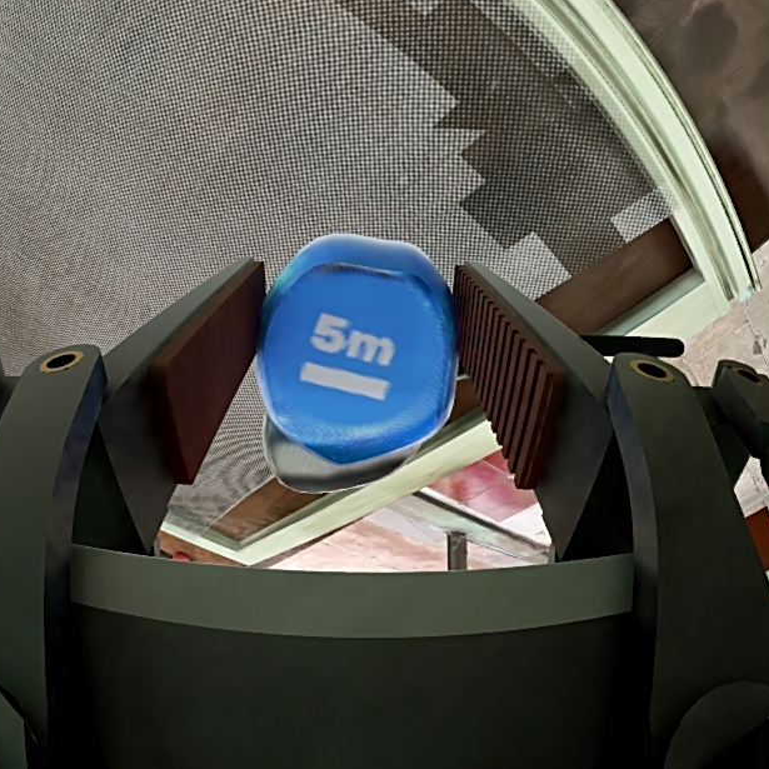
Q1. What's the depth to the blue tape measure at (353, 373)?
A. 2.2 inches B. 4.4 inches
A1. B.

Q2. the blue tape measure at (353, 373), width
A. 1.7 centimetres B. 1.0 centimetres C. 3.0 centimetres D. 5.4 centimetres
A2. D.

